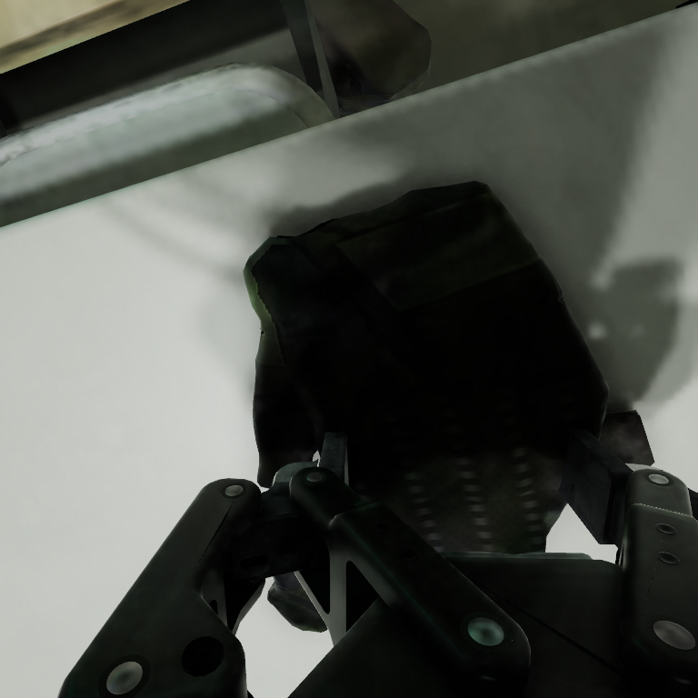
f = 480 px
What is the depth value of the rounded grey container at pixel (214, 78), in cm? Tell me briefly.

From the lens, the rounded grey container at pixel (214, 78) is about 39.3 centimetres away.

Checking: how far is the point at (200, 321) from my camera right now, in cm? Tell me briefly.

The estimated depth of the point at (200, 321) from the camera is 17.0 centimetres.

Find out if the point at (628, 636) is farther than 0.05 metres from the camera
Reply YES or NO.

YES

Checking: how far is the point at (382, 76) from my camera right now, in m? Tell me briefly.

The point at (382, 76) appears at a camera distance of 0.415 metres.

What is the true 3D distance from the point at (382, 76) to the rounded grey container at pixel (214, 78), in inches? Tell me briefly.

Straight-line distance, the point at (382, 76) to the rounded grey container at pixel (214, 78): 5.5 inches.

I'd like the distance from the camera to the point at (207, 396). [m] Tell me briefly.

The distance from the camera to the point at (207, 396) is 0.176 metres.

